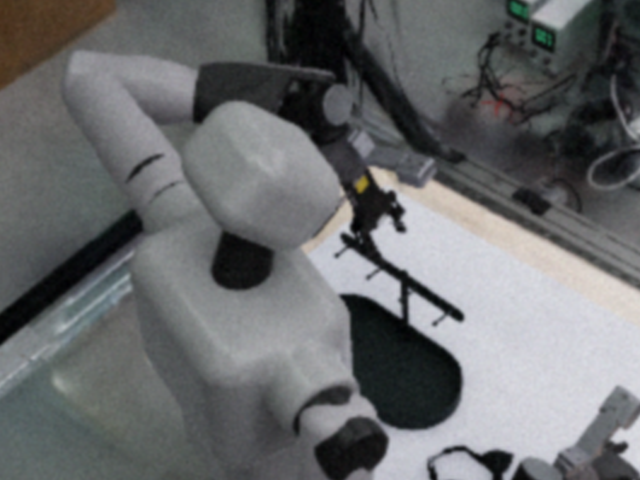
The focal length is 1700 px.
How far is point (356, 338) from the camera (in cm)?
273.3
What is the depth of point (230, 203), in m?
1.877
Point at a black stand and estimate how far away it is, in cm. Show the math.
Location: (382, 341)
Opposite edges: (393, 263), (422, 428)
Size in pixels = √((422 − 393)² + (428 − 263)²) = 168 px
True size ≈ 25.8 cm
Distance from the camera = focal length × true size / size in pixels = 1700 × 25.8 / 168 = 261.1 cm
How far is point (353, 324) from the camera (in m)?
2.753
